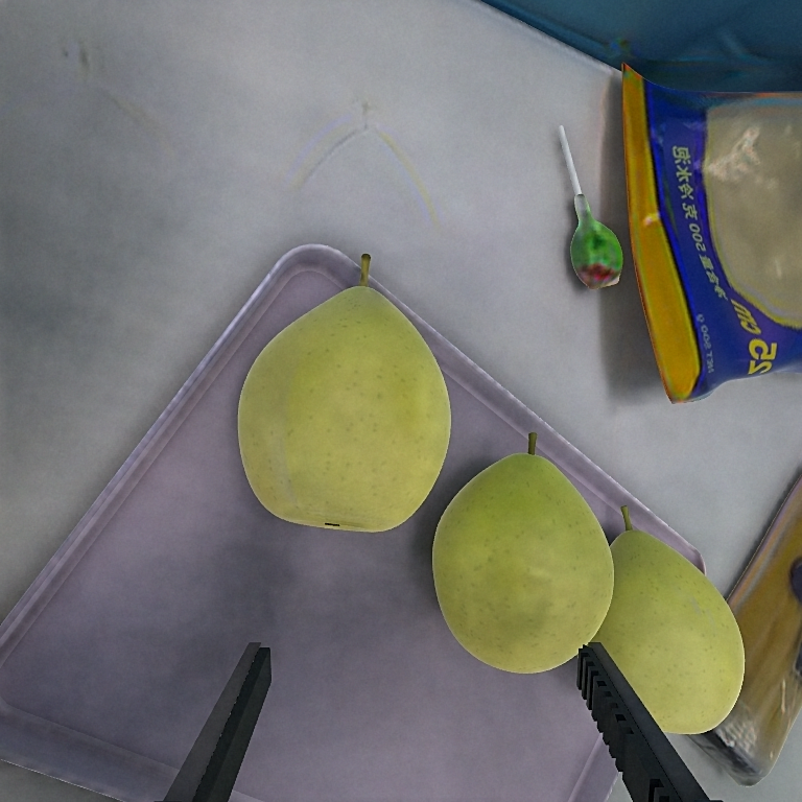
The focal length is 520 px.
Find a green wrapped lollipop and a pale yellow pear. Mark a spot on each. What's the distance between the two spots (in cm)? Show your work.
Green wrapped lollipop: pixel (587, 258), depth ≈ 26.1 cm
Pale yellow pear: pixel (370, 395), depth ≈ 15.4 cm
Gap in the image plane ≈ 12.5 cm
Depth gap = 26.1 - 15.4 = 10.7 cm
Total distance = √(gap in the image plane² + depth gap²) = √(12.5² + 10.7²) = 16.5 cm
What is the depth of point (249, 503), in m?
0.21
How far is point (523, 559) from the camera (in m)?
0.18
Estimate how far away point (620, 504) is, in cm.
29.0
